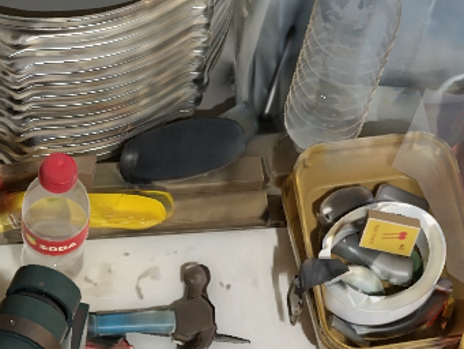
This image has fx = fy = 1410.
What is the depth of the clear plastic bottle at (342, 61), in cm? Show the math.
True size ~ 7.5 cm
Opposite edges: (302, 48), (380, 75)
Size in the image = sqrt((380 - 302)**2 + (75 - 48)**2) = 83 px
Depth = focal length * true size / size in the image = 1410 * 7.5 / 83 = 127.4 cm
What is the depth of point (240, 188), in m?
1.355
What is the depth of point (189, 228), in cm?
134.0
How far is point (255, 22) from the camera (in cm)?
142.6
